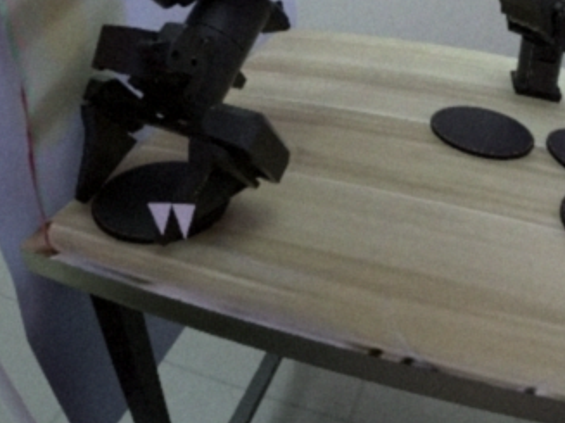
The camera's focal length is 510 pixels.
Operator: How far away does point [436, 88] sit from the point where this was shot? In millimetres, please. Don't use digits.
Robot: Five hundred eighty-five millimetres
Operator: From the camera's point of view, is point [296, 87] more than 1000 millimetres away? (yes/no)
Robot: No
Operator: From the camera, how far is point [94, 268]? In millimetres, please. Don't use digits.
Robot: Three hundred twenty-five millimetres
